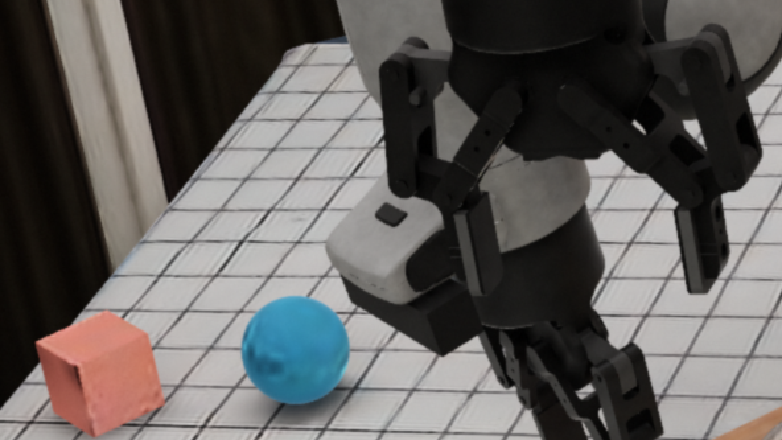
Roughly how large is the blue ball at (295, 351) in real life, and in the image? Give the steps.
Actual span ≈ 6.3 cm
Endpoints: (295, 295), (295, 403)
Span in the image = 403 − 295 = 108 px
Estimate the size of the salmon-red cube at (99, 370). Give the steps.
Actual span ≈ 6.9 cm
Endpoints: (78, 322), (123, 424)
Span in the image = √((123 − 78)² + (424 − 322)²) = 111 px
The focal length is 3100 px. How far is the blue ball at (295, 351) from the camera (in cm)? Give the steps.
Depth = focal length × actual span / span in the image = 3100 × 6.3 / 108 = 180.8 cm
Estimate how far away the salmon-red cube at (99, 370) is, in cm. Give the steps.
Depth = focal length × actual span / span in the image = 3100 × 6.9 / 111 = 192.7 cm
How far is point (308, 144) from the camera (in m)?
2.165
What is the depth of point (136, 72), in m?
2.386
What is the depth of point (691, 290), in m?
1.202
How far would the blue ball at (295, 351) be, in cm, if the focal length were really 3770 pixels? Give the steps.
Depth = focal length × actual span / span in the image = 3770 × 6.3 / 108 = 219.9 cm
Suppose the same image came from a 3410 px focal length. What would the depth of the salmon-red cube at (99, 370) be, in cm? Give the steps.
Depth = focal length × actual span / span in the image = 3410 × 6.9 / 111 = 212.0 cm
